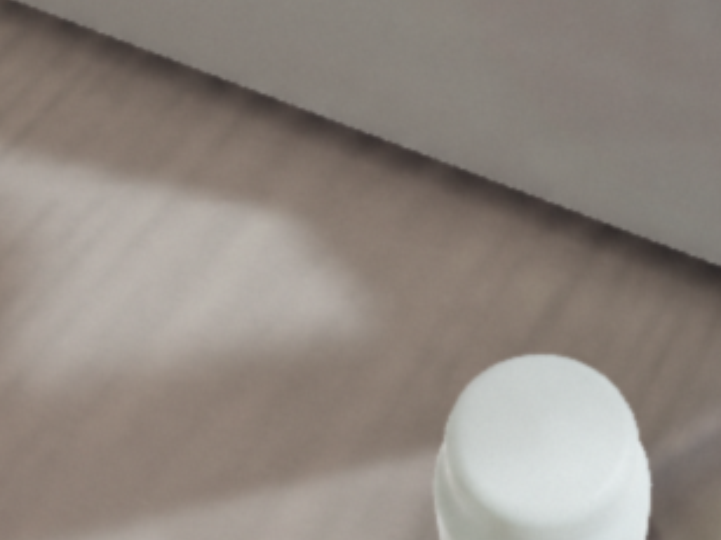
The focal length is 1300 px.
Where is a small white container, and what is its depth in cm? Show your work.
Position in the image: (581, 482)
Opposite edges: (439, 527), (647, 527)
Span in pixels = 647 − 439 = 208 px
Physical span ≈ 3.7 cm
Distance from the camera = focal length × physical span / span in pixels = 1300 × 3.7 / 208 = 23.1 cm
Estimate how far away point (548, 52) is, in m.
0.301
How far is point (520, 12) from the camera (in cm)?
29.6
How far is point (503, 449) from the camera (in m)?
0.223
